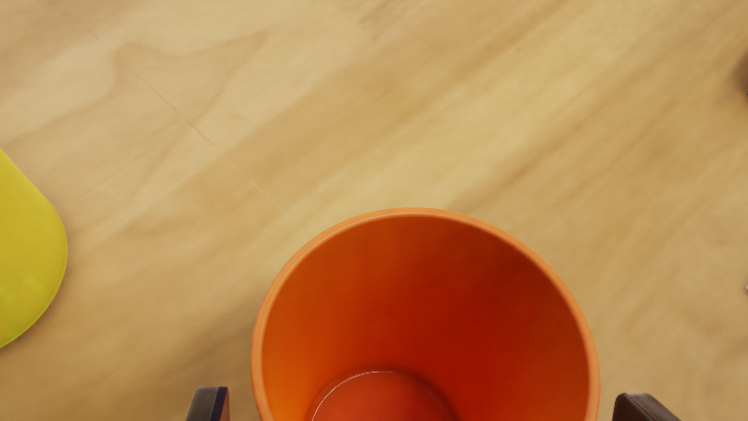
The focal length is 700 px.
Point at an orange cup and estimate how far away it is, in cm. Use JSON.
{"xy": [437, 367], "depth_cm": 22.8}
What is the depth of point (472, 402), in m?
0.22
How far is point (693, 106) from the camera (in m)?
0.30
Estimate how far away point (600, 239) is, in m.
0.27
